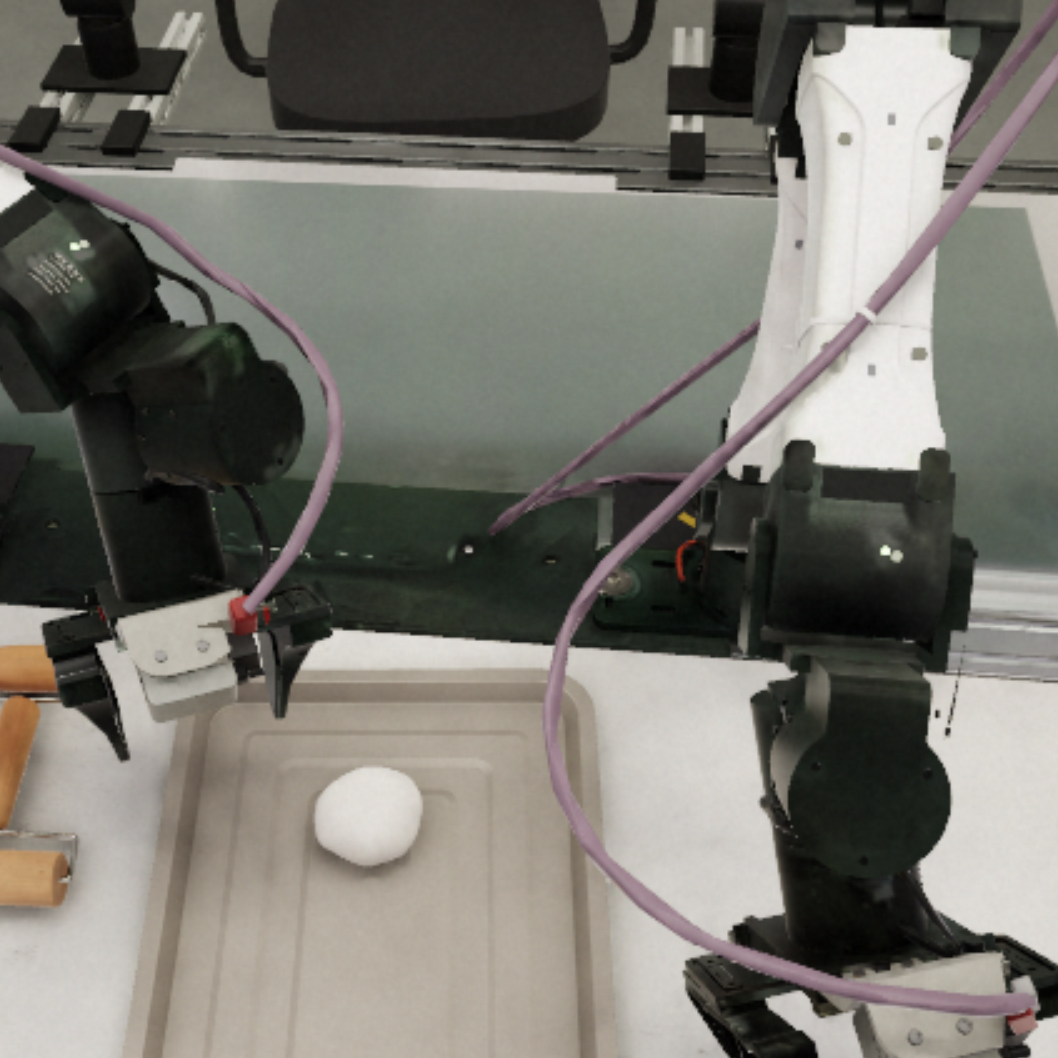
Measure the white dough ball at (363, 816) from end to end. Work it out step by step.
Actual size ≈ 6.0 cm
Edges: (315, 816), (419, 816)
Apparent size = 419 - 315 = 104 px
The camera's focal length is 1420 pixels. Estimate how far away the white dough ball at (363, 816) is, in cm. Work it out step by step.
Depth = focal length * actual size / apparent size = 1420 * 6.0 / 104 = 81.9 cm
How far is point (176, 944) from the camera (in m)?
0.798
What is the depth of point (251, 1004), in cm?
77.3
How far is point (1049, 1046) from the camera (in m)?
0.745
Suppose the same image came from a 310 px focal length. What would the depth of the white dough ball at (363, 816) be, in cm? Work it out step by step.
Depth = focal length * actual size / apparent size = 310 * 6.0 / 104 = 17.9 cm
